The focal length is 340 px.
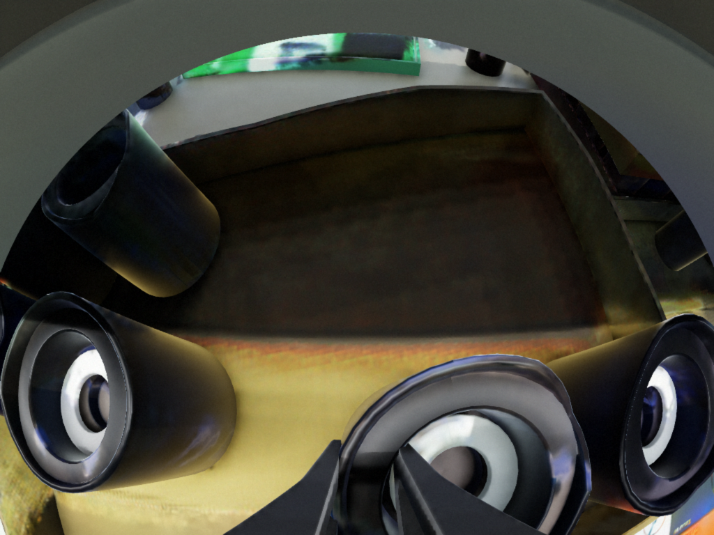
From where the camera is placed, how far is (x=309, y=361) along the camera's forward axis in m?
0.218

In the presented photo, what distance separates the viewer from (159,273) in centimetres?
20.2

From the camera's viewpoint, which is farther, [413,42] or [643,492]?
[413,42]

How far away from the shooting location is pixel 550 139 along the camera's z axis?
0.263m

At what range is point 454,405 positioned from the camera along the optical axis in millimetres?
97

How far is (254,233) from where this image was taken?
25.6 centimetres

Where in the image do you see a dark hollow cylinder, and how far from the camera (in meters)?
[90,393], 0.133 meters

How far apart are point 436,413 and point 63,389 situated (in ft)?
0.602

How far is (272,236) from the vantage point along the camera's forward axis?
0.255m

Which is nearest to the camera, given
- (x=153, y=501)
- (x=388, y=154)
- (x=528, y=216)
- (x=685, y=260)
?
(x=153, y=501)

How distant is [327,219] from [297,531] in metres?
0.230

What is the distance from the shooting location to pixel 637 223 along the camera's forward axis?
1.424 ft

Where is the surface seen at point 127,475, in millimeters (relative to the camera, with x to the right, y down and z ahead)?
(-96, 87, 98)

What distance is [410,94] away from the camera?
24.5 centimetres

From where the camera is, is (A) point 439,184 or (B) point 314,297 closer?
(B) point 314,297

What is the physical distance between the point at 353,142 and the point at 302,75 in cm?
38.5

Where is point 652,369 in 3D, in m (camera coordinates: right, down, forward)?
(0.131, 0.045, 0.103)

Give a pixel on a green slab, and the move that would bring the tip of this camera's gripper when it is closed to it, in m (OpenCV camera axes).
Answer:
[320, 60], offset (-0.072, -0.451, 0.438)

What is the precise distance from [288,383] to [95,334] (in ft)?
0.425
